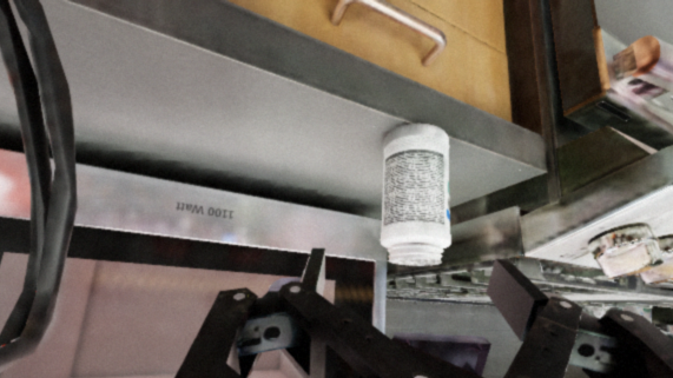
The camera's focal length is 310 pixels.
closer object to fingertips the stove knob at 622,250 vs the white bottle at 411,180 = The white bottle
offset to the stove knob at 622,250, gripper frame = Right 21.0 cm, down 4.0 cm, forward 9.7 cm
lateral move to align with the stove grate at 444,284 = Right 9.9 cm
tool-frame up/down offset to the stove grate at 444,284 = Down 15.4 cm
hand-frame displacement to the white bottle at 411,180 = Right 1.3 cm, up 2.8 cm, forward 6.8 cm
